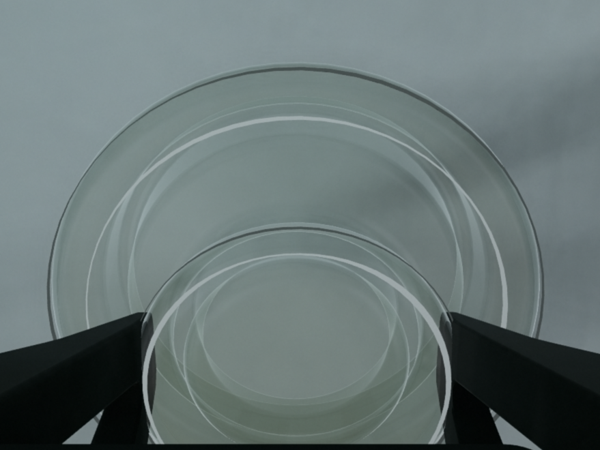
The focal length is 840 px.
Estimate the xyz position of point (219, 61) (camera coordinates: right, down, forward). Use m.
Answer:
(-0.017, -0.035, 0.178)

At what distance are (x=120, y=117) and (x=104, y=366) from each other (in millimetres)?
81

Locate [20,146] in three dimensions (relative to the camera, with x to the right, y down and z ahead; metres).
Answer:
(-0.062, -0.017, 0.185)

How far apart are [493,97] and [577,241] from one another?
4.1 cm

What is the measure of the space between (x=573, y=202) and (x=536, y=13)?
4.4 centimetres

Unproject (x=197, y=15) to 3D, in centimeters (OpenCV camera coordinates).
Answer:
(-2.1, -4.4, 17.5)

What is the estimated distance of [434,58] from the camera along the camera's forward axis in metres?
0.178

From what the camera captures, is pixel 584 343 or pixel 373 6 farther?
pixel 584 343

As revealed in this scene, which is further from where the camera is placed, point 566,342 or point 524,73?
point 566,342

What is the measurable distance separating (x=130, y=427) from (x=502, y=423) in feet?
0.369

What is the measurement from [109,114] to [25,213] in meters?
0.031

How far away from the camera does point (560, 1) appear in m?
0.174

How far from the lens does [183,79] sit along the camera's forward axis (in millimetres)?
180

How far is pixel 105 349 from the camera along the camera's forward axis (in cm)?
11.6

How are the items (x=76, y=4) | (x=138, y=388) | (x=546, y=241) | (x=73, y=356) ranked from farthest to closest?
(x=546, y=241), (x=76, y=4), (x=138, y=388), (x=73, y=356)

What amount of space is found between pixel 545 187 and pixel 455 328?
0.067 metres

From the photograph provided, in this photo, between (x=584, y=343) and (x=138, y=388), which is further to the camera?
(x=584, y=343)

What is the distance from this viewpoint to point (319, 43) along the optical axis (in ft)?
0.581

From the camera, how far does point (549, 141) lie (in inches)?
7.30

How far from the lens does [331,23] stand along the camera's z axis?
6.91 inches

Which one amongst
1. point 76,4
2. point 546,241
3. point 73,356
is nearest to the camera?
point 73,356

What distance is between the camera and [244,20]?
6.89 inches

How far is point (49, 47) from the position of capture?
17.7 centimetres
